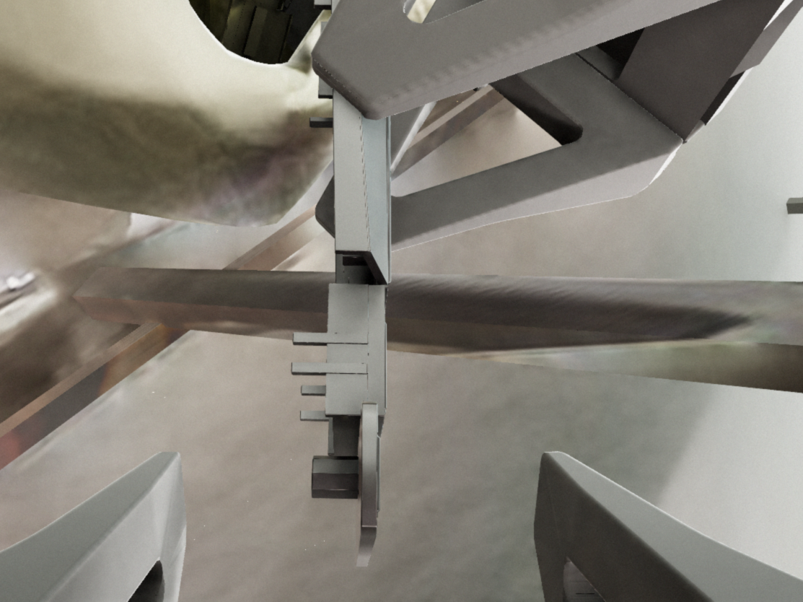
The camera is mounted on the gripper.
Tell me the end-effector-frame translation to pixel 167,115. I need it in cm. 9.3 cm to the left, 2.7 cm down, 34.2 cm forward.
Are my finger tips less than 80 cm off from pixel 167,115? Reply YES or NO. YES.
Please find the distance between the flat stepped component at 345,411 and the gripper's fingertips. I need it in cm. Roughly 1.1 cm.
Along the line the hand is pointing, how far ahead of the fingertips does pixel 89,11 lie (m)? Roughly 0.325 m.
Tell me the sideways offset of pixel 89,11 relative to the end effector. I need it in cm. 12.3 cm to the left.
